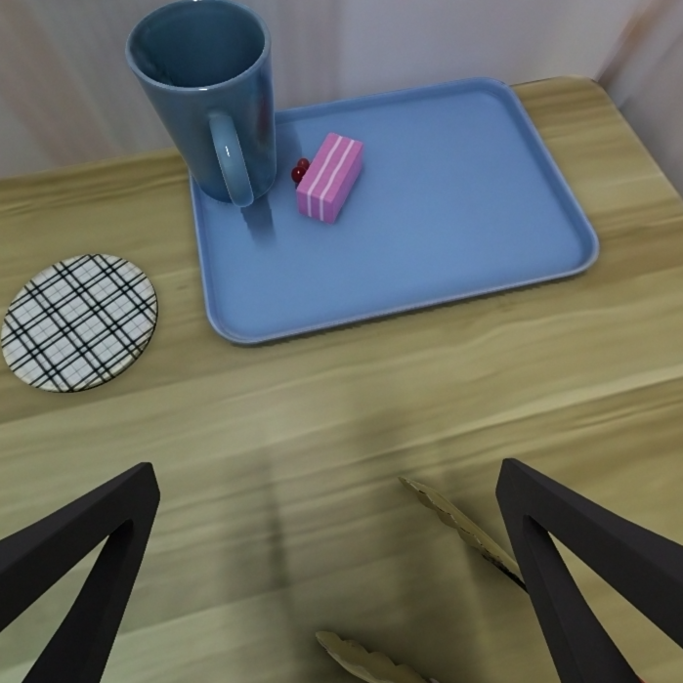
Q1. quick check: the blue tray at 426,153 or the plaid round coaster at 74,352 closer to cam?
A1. That's the plaid round coaster.

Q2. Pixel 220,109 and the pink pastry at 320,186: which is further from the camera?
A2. the pink pastry at 320,186

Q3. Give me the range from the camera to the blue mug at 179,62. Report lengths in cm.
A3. About 25.8 centimeters.

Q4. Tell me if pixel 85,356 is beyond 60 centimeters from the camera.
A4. no

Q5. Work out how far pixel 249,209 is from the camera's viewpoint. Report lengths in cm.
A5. Depth: 30.4 centimeters.

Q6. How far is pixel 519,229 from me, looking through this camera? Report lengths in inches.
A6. Maybe 12.0 inches.

